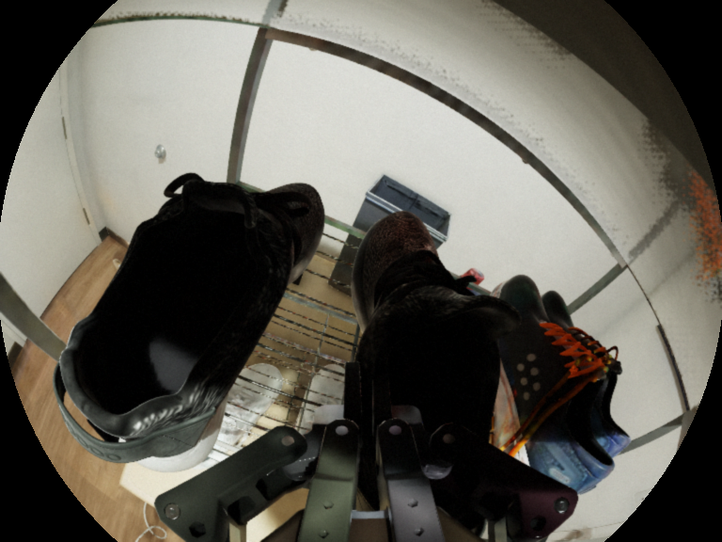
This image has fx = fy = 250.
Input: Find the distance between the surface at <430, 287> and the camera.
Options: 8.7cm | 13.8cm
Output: 13.8cm
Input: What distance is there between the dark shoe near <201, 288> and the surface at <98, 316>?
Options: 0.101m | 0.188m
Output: 0.101m
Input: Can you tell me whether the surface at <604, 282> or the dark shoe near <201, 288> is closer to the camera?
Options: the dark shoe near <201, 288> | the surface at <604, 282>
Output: the dark shoe near <201, 288>
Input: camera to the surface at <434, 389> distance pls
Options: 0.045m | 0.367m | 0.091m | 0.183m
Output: 0.183m
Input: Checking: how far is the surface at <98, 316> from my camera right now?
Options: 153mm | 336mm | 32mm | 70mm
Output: 70mm
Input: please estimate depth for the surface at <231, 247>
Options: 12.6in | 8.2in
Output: 8.2in
